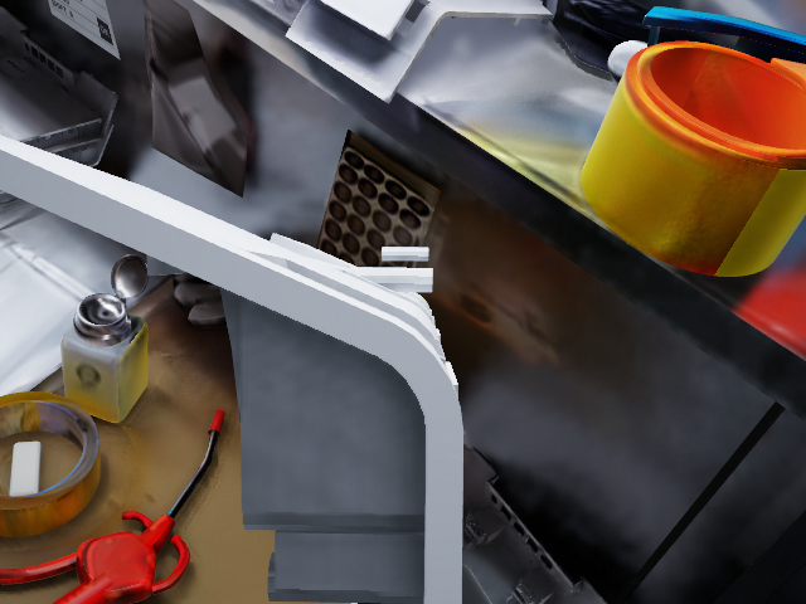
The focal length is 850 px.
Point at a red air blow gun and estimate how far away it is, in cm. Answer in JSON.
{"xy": [102, 561], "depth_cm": 59.3}
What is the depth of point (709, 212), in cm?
31.2
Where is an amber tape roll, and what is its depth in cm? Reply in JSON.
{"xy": [87, 471], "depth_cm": 62.5}
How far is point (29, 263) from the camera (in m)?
0.771
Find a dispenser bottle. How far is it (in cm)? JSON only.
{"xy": [97, 384], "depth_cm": 66.6}
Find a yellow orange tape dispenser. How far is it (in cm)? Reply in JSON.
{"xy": [739, 151], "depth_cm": 29.8}
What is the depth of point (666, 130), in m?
0.305
